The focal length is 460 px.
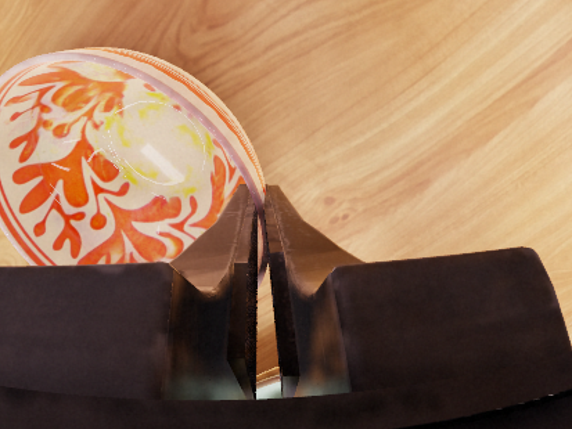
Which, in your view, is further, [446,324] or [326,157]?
[326,157]

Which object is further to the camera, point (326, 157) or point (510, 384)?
point (326, 157)

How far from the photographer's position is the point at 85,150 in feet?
0.590

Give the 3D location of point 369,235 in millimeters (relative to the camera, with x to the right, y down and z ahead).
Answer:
(40, 11, 217)

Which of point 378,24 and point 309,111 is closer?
point 378,24

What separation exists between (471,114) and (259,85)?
0.089 meters

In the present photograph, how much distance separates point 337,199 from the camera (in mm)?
208

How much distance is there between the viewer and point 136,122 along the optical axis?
176 millimetres

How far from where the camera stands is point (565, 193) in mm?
189

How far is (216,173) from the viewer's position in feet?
0.591

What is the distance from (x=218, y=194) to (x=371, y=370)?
0.507ft

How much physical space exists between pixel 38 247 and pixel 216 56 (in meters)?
0.111

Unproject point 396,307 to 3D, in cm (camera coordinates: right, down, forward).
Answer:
(0.9, 0.7, 3.5)

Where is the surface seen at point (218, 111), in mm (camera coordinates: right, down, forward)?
(-19, -29, 124)

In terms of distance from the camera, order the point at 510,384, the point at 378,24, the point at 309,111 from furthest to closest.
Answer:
the point at 309,111 > the point at 378,24 > the point at 510,384

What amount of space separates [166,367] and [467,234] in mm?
201

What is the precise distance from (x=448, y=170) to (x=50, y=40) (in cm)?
19.1

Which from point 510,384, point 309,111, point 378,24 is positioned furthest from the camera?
point 309,111

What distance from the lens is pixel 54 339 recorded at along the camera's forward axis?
33 mm

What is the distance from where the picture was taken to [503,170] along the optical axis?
0.188 metres

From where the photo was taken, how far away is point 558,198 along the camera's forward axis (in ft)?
0.628

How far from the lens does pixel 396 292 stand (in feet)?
0.116

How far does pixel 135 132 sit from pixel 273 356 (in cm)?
16.7
